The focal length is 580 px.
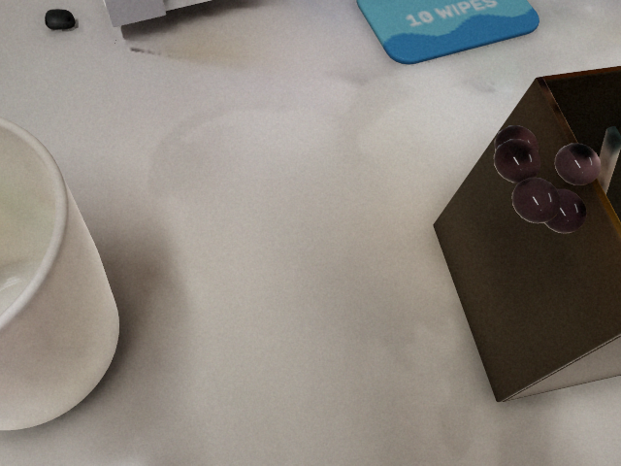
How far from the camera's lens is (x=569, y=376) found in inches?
8.08

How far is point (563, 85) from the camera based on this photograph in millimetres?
189

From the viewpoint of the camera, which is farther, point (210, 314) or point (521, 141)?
point (210, 314)

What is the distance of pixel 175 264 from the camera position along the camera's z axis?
0.815ft

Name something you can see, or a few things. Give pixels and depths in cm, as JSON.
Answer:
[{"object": "utensil", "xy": [521, 170], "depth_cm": 14.5}]

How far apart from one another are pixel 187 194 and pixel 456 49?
16.4 centimetres

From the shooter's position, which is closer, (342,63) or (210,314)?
(210,314)

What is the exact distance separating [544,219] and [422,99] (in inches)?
6.73

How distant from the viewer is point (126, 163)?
10.72 inches

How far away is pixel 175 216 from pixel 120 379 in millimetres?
73

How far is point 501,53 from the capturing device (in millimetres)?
318

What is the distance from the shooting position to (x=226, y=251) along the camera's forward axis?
0.828ft

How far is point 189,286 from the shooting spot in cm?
24.4

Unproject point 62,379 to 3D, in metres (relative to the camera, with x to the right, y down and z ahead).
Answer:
(-0.078, 0.046, 0.185)

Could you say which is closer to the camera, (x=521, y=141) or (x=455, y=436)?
(x=521, y=141)

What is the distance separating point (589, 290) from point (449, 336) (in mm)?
77

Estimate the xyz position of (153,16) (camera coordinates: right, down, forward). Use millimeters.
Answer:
(-80, -110, 298)

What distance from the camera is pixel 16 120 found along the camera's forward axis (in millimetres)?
281
